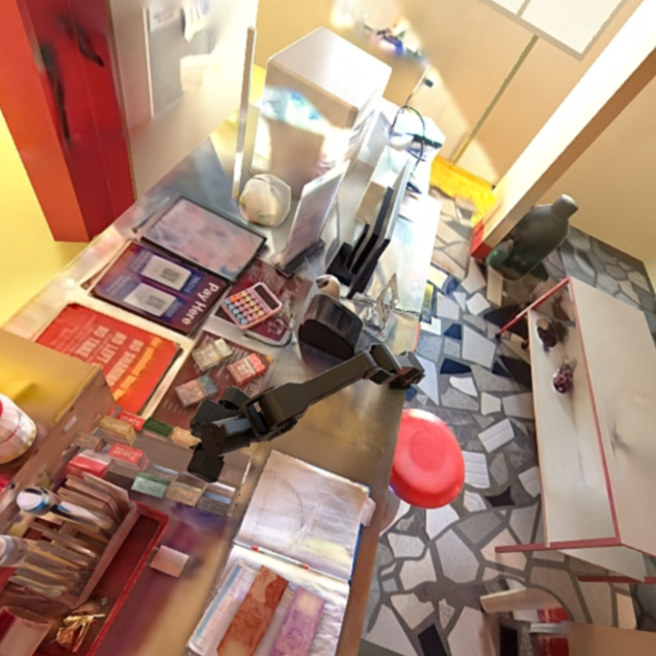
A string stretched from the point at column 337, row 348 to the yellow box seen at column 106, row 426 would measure 23.3 inches.
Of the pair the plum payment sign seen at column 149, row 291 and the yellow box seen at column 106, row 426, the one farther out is the plum payment sign.
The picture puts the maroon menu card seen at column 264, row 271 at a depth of 47.7 inches.
